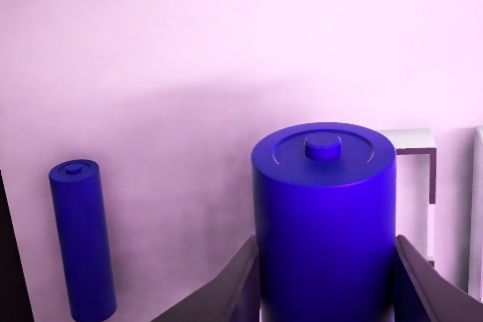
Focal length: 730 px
Straight-line range from the fingertips to the thin blue rod at (x=83, y=258): 8.2 centimeters.
